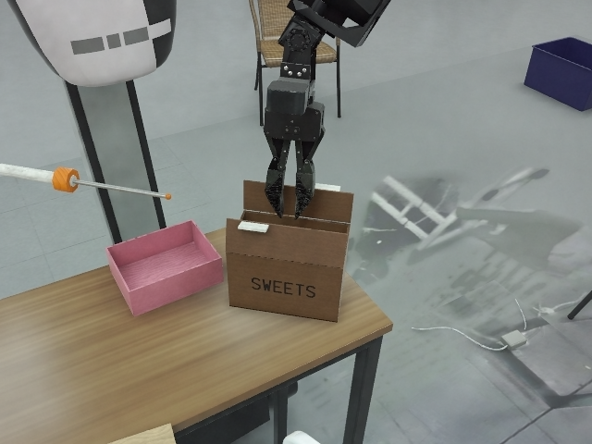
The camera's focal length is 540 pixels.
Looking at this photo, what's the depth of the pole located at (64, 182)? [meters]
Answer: 0.70 m.
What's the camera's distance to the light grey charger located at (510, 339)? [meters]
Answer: 1.97 m.
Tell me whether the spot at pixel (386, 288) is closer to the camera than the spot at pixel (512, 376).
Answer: No.
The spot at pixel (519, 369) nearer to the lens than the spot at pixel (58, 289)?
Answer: No.
